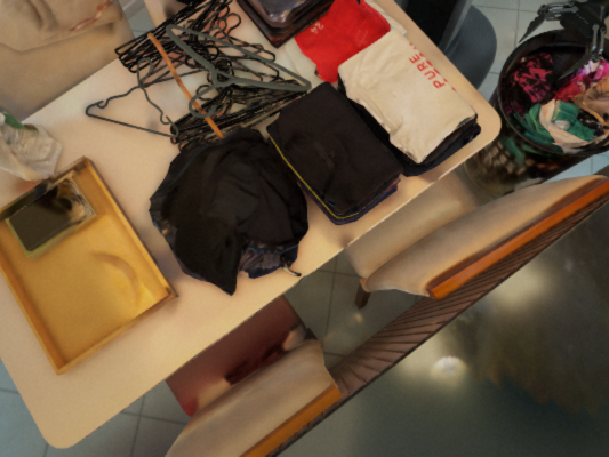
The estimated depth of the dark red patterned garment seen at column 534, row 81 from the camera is 142 cm.
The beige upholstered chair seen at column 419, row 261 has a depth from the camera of 99 cm.
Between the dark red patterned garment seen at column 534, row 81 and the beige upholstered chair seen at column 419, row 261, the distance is 82 cm.
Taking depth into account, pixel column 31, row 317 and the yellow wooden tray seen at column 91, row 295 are 14 cm apart.
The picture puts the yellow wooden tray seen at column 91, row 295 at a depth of 108 cm.
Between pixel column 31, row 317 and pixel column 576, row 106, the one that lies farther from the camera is pixel column 576, row 106.
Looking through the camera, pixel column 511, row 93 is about 142 cm away.
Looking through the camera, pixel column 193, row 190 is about 102 cm away.
